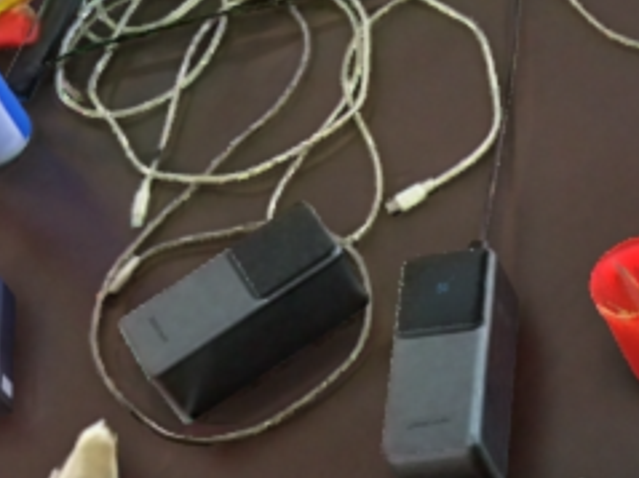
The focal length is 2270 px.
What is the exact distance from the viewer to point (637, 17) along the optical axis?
1.33m

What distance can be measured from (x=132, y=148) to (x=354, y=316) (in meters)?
0.23

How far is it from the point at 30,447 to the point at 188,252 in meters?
0.15

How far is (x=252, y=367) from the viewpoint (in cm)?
126.1

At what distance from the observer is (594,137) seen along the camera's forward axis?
1.29m

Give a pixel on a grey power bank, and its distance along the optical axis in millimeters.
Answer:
[479, 308], 1178 millimeters

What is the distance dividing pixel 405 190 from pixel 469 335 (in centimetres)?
16.2

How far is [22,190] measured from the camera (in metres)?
1.44

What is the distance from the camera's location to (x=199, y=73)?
1.44 meters

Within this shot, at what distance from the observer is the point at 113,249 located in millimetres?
1377

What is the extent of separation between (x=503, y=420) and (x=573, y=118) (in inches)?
8.40

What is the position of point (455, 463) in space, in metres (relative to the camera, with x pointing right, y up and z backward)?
(0.069, -0.113, -1.141)

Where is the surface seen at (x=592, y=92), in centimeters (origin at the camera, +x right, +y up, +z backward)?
(15.7, 8.5, -131.1)

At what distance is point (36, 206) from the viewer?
1425 mm

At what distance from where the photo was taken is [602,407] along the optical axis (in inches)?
46.34
